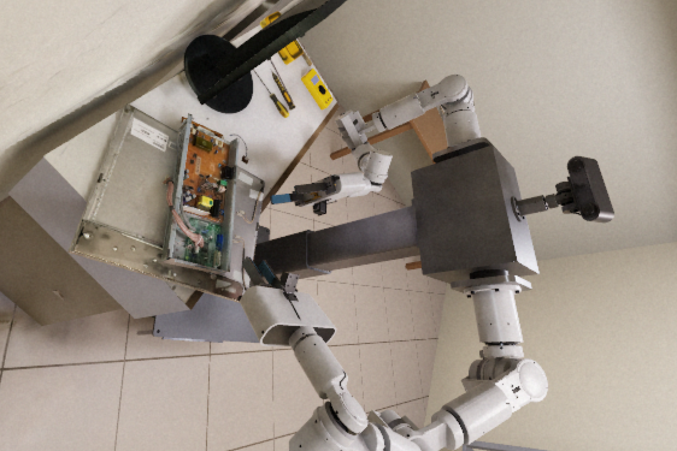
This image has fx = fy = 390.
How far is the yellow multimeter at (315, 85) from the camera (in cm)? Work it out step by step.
Physical size ≈ 12.7 cm
Edges: (306, 72), (328, 105)
Size in the image = √((328 − 306)² + (105 − 72)²) = 40 px
Depth = focal length × physical size ÷ size in the image = 390 × 12.7 ÷ 40 = 123.8 cm
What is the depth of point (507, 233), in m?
0.91
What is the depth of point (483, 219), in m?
0.96
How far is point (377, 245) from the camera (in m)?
1.18
